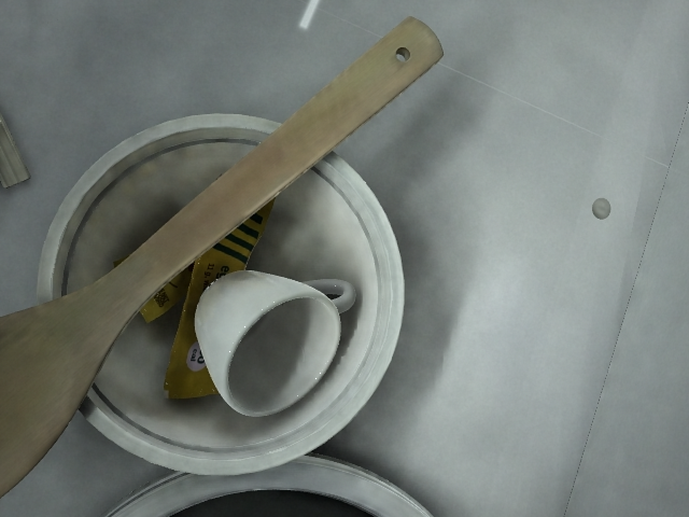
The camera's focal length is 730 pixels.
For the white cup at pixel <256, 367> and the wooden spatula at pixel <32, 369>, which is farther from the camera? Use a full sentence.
Out of the white cup at pixel <256, 367> and the wooden spatula at pixel <32, 369>, the one further from the camera is the white cup.
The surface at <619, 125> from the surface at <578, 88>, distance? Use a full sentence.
distance from the surface at <619, 125> to the surface at <578, 88> is roughly 31 mm
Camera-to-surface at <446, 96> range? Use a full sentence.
The surface at <446, 96> lies at roughly 401 mm from the camera.
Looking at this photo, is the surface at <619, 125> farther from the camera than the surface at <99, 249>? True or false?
true
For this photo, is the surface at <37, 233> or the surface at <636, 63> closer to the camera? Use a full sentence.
Between the surface at <37, 233> and the surface at <636, 63>, the one closer to the camera is the surface at <37, 233>.
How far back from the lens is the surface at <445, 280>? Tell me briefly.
The camera depth at the surface at <445, 280> is 387 mm.
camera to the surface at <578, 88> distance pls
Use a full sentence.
The surface at <578, 88> has a depth from the camera of 416 mm.
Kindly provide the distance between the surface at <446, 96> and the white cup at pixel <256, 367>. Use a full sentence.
Going straight from the surface at <446, 96> to the white cup at pixel <256, 367> covers 179 mm.
